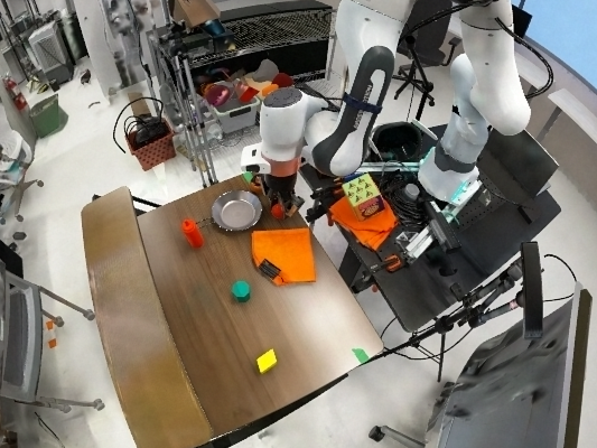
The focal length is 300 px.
The camera is separated from the orange folded cloth @ x=287, y=266 by 71 centimeters.
Of the large grey panel @ x=491, y=426 and the steel pan @ x=246, y=206, the camera is farther from the steel pan.
The width of the orange folded cloth @ x=287, y=266 is 14 centimeters.
Of the two, the cable basket @ x=146, y=139 and the colourful picture cube @ x=358, y=197, the farther is the cable basket.
